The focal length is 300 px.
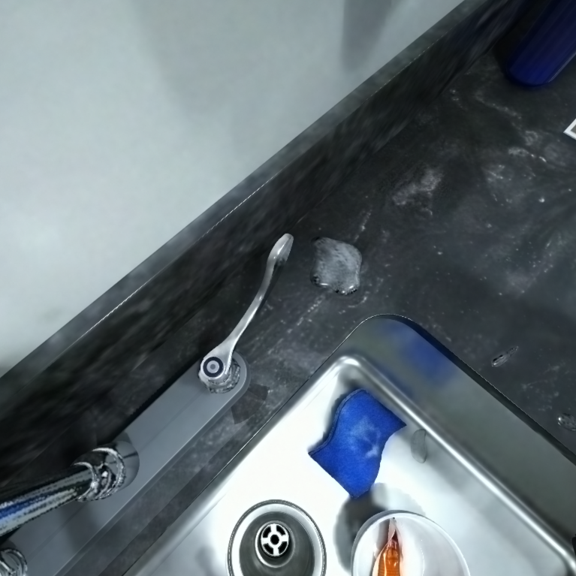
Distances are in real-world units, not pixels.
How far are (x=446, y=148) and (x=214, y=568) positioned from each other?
0.561 metres

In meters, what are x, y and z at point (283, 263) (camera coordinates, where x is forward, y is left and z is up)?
(0.224, 0.005, 0.016)

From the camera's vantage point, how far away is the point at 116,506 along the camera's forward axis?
20.0 cm

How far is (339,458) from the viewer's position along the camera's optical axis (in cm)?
36.5

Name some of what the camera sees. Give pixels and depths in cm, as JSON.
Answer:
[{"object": "blue kitchen sponge", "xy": [358, 440], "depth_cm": 37.3}]

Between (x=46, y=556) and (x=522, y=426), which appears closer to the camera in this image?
(x=46, y=556)

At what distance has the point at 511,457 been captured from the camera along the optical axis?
0.347m

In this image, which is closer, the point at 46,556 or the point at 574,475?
the point at 46,556

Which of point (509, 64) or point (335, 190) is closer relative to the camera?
point (335, 190)

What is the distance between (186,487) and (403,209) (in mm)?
344

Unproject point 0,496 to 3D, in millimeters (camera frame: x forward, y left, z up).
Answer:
(105, 118, -86)

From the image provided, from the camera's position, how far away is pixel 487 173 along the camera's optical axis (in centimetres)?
37.9

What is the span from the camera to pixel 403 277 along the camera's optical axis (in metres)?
0.320

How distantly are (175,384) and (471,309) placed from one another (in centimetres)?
28.4

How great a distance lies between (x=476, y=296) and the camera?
12.56 inches

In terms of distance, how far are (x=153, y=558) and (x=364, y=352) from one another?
36.1cm

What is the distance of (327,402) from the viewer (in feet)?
1.332

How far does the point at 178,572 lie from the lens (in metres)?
0.316
